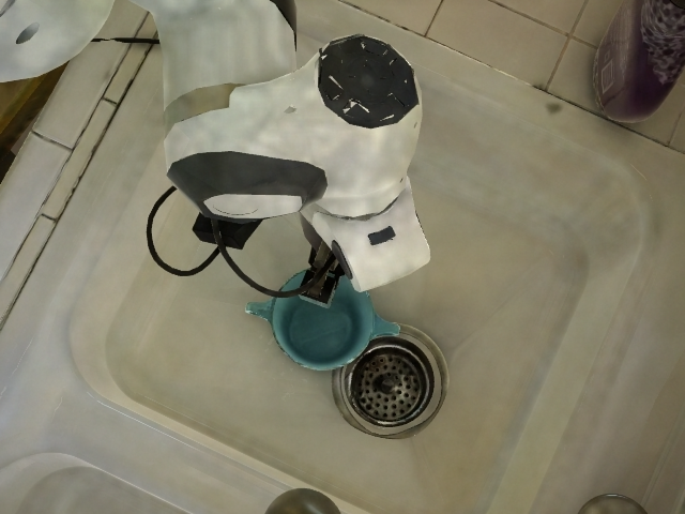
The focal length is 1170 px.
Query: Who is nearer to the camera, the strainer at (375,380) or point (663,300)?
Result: point (663,300)
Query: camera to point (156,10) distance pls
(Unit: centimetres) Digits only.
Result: 80.2
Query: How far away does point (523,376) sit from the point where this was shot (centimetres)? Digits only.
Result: 113.9
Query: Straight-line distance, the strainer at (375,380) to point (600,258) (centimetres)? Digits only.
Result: 26.3
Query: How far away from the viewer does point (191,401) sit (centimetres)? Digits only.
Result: 113.4
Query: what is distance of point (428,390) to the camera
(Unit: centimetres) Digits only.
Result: 117.1
